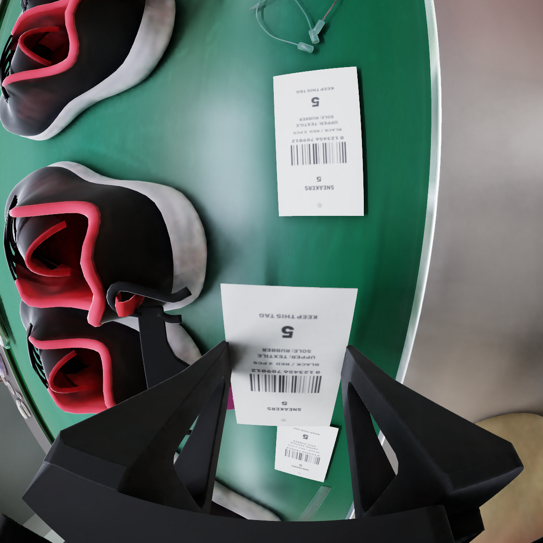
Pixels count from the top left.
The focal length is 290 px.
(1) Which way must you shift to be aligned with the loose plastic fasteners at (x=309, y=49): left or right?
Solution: Right.
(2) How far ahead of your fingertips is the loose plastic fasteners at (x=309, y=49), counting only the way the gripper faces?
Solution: About 7.5 centimetres.
